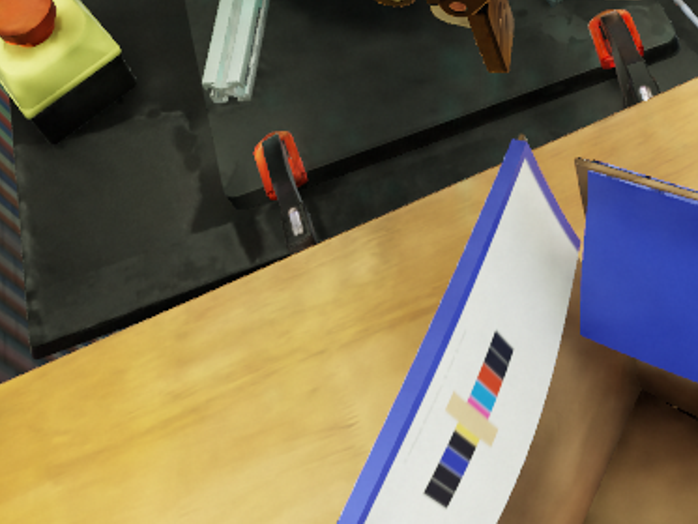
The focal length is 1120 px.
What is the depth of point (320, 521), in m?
0.54
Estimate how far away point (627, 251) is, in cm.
34.8
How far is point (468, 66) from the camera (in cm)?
74.4
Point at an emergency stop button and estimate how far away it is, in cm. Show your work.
Position in the image: (85, 66)
Opposite edges: (5, 87), (97, 20)
Size in the image = √((97 - 5)² + (87 - 20)²) = 114 px
Actual size ≈ 7.5 cm
Depth = focal length · actual size / size in the image = 1120 · 7.5 / 114 = 73.7 cm
